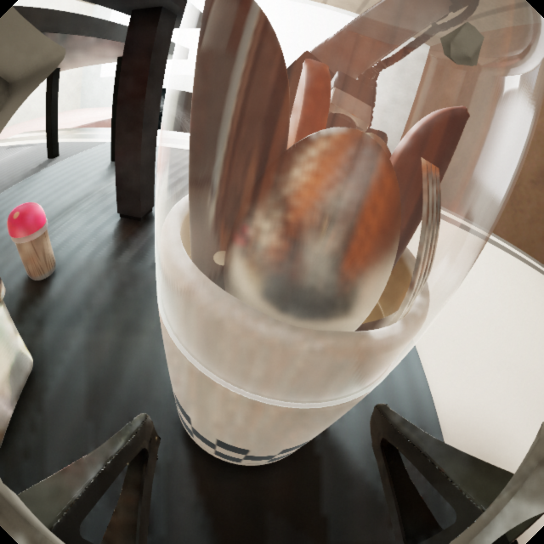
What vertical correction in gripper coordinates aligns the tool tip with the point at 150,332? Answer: 3.7 cm down
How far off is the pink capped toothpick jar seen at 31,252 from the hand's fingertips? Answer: 28.1 cm
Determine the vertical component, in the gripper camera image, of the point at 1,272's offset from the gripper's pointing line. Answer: 2.2 cm up
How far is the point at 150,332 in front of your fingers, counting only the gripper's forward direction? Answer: 12.5 cm
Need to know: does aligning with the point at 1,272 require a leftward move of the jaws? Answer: yes
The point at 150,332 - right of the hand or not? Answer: no
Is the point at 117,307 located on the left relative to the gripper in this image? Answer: yes
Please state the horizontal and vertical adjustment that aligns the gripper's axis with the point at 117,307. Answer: 14.2 cm left, 2.1 cm down
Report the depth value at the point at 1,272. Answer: 19.3 cm
